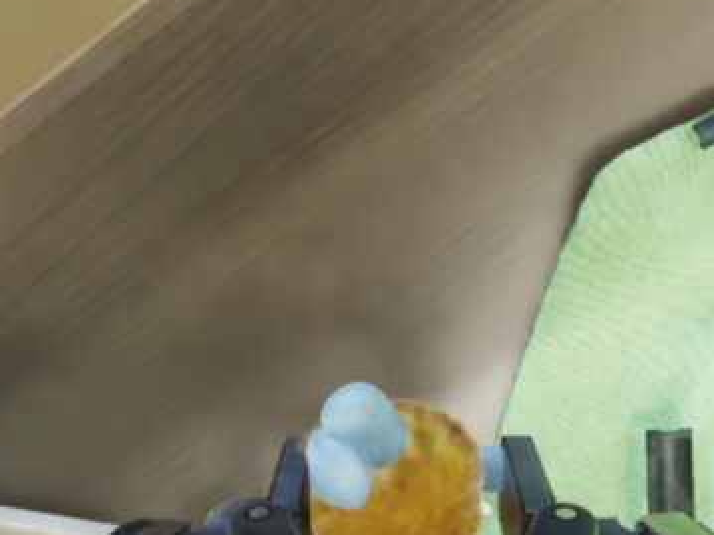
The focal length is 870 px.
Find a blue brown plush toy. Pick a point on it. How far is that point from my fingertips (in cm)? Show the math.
Where the fingertips would meet: at (409, 472), depth ≈ 21.2 cm
Blue brown plush toy: at (412, 514), depth ≈ 18.2 cm
Forward = object depth - fingertip depth = 18.2 - 21.2 = -3.0 cm
Right of the fingertips ≈ 0.0 cm
Down from the fingertips ≈ 0.1 cm
Total distance = √(forward² + right² + down²) = √((-3.0)² + 0.0² + 0.1²) = 3.0 cm
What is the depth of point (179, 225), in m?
0.244
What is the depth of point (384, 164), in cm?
24.2
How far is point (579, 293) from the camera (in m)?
0.247
